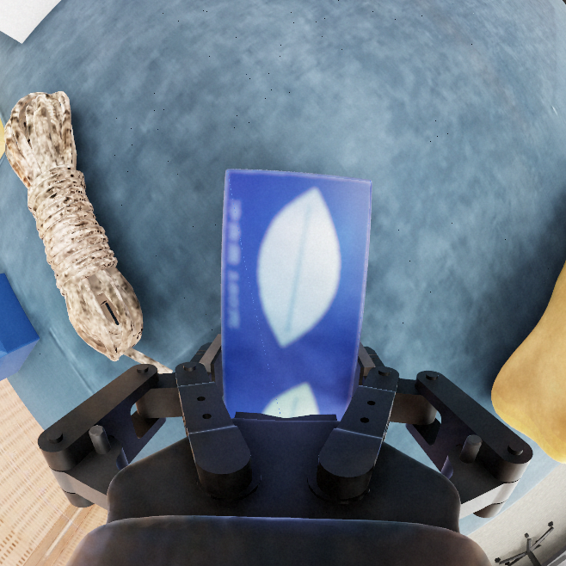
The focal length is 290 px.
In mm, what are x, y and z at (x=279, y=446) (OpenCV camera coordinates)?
(-1, 43, 69)

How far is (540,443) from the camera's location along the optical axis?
10.1 cm

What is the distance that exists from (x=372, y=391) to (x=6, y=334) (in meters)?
0.23

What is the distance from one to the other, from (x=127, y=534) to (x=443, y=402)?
0.09m

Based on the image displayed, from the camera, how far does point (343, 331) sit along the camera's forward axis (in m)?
0.11

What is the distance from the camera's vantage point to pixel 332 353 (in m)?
0.12

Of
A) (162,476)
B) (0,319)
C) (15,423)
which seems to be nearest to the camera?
(162,476)

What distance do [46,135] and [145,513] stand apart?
18.1 cm

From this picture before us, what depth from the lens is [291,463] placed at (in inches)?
2.46

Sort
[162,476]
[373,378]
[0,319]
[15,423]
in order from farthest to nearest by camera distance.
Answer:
[15,423]
[0,319]
[373,378]
[162,476]

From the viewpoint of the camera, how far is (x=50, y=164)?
119 mm

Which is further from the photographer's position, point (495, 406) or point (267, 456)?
point (495, 406)

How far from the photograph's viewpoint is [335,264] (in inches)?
4.29

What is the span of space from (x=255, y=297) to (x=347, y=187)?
0.178ft

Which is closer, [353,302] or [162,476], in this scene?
[162,476]

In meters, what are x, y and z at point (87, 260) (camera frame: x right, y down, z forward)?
(-0.100, -0.011, 0.126)

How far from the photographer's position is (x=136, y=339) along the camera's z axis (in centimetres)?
14.8

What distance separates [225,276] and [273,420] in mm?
56

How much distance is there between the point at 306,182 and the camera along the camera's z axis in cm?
10.4

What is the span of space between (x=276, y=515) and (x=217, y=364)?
79 mm

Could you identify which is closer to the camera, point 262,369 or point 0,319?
point 262,369

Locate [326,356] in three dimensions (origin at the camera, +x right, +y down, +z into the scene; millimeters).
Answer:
(17, 30, 115)

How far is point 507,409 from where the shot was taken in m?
0.14
